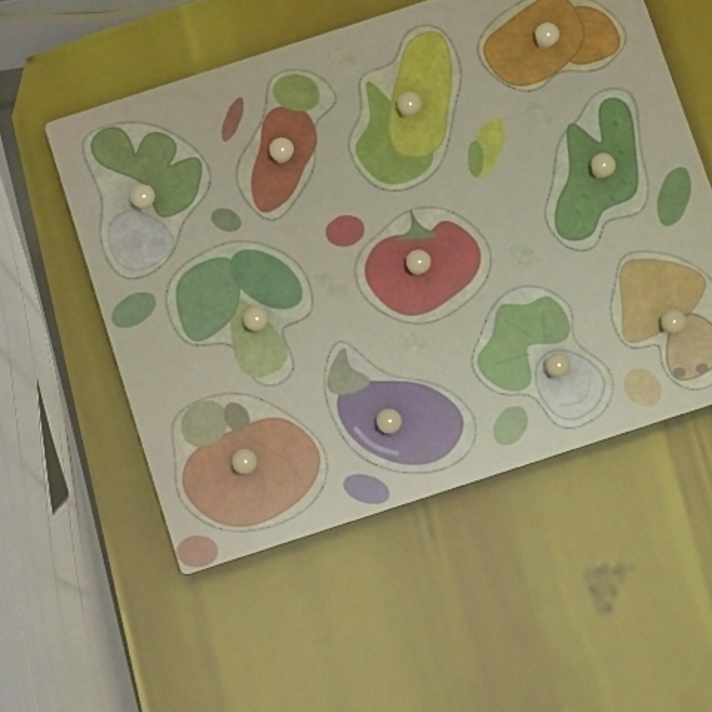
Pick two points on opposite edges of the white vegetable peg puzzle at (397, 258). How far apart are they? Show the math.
Physical span ≈ 29.4 cm
Endpoints: (112, 350), (701, 161)
Span in pixels = √((701 - 112)² + (350 - 161)²) = 619 px
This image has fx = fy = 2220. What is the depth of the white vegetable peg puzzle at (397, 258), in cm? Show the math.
Distance from the camera = focal length × physical span / span in pixels = 2220 × 29.4 / 619 = 105.4 cm
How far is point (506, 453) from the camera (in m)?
1.03
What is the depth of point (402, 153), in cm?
106.2
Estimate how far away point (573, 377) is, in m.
1.03
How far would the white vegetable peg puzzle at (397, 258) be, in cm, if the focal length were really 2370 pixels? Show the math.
Distance from the camera = focal length × physical span / span in pixels = 2370 × 29.4 / 619 = 112.6 cm
